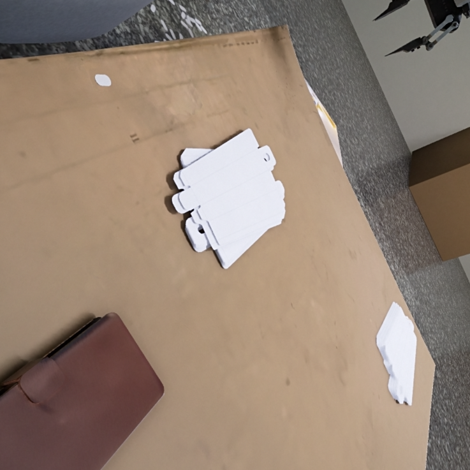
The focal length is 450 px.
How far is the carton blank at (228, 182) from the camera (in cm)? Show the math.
True size ~ 11.6 cm
Edge pixels: (210, 152), (258, 229)
Apparent size = sqrt((258 - 210)**2 + (229 - 152)**2) = 91 px
Depth = focal length * true size / apparent size = 450 * 11.6 / 91 = 57.4 cm
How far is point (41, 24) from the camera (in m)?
0.491
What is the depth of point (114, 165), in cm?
42.4
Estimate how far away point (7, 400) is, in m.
0.270
